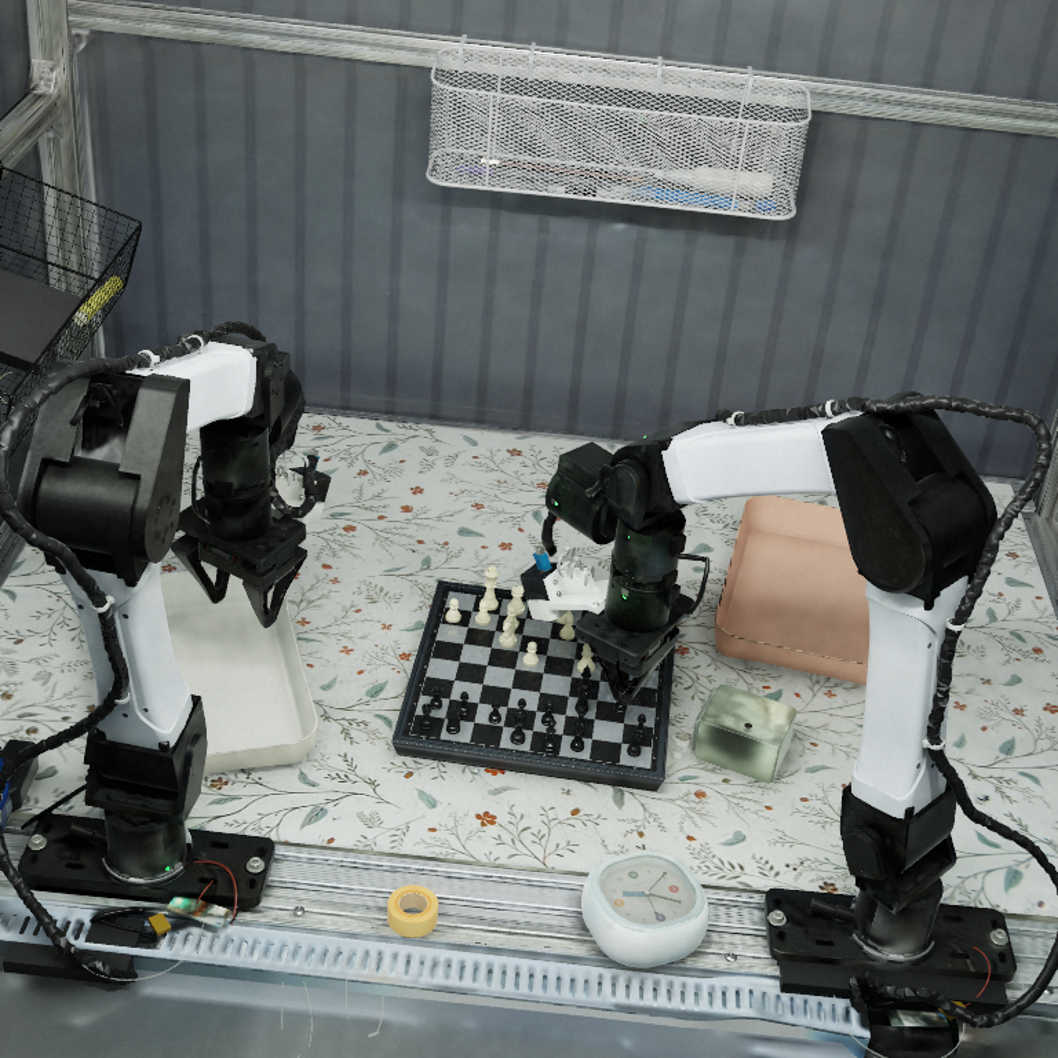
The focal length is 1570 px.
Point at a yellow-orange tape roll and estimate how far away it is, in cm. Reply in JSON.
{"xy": [398, 898], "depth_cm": 127.4}
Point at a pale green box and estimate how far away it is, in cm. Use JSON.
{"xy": [733, 741], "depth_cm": 143.4}
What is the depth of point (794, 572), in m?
1.719
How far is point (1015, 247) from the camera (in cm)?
178.2
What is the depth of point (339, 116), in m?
1.757
